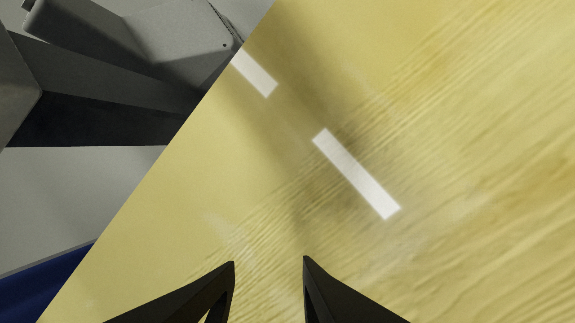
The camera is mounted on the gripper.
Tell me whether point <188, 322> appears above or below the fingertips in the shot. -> below
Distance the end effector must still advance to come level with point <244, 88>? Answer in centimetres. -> 11.6 centimetres
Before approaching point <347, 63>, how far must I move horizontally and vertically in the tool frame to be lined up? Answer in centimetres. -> 6.1 centimetres right, 12.6 centimetres up
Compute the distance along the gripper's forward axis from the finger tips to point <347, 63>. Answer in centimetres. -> 9.1 centimetres
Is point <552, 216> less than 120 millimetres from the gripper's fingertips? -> no
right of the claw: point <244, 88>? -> no
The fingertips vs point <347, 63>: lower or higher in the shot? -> lower
